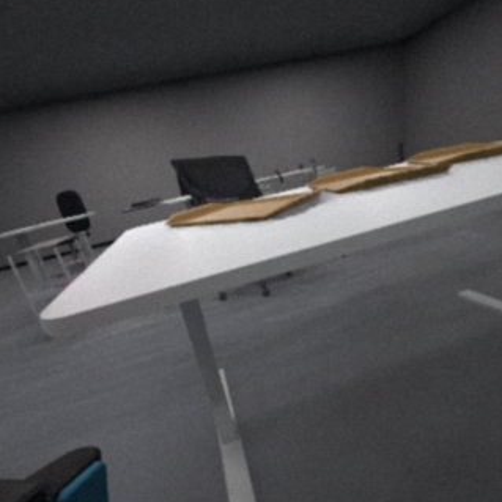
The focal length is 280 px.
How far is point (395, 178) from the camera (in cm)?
71.7
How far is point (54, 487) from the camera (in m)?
0.08
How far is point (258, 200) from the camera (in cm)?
94.4
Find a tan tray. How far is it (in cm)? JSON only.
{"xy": [213, 211], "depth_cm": 96.5}
